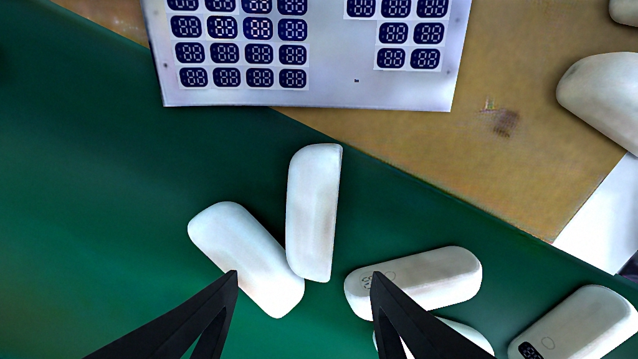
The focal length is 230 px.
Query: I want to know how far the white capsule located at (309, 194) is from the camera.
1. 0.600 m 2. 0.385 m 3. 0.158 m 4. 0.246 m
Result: 3
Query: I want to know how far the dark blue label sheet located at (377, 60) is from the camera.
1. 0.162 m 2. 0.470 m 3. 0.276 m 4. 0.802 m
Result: 1
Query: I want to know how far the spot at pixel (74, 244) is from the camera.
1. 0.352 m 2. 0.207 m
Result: 2
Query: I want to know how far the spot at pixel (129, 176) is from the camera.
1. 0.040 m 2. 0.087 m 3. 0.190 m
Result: 3
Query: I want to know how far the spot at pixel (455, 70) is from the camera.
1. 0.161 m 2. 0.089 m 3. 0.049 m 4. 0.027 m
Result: 1
